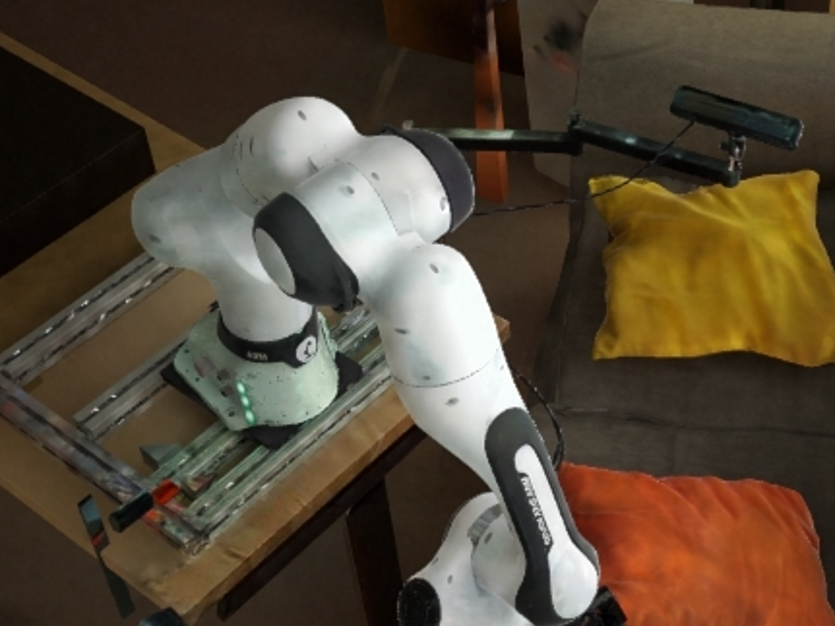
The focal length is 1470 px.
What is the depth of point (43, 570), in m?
2.763
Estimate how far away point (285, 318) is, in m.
1.762
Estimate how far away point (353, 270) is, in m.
1.347
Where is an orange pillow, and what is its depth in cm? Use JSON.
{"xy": [731, 578], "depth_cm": 187.8}
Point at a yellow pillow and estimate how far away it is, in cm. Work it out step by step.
Position in the image: (679, 305)
Edges: (604, 265), (832, 268)
Size in the image = √((832 − 604)² + (268 − 265)²) = 228 px
Real size ≈ 37.7 cm
Depth = focal length × real size / size in the image = 1470 × 37.7 / 228 = 243.1 cm
